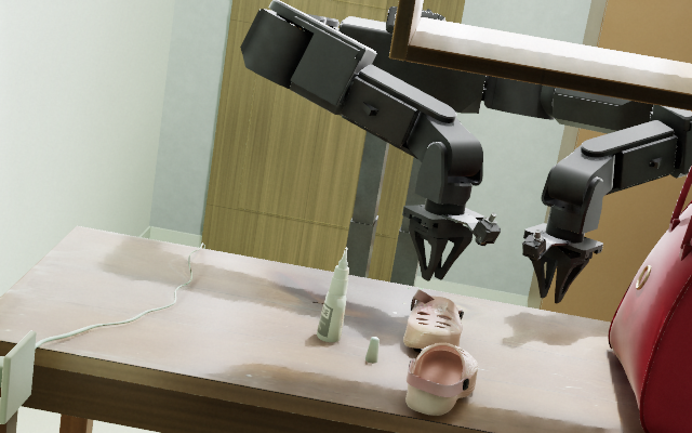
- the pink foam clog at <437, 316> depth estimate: 162 cm
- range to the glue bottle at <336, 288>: 158 cm
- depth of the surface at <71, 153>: 344 cm
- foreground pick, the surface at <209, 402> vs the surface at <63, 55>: The surface at <209, 402>
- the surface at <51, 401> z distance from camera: 148 cm
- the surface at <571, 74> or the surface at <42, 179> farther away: The surface at <42, 179>
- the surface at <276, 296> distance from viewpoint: 173 cm
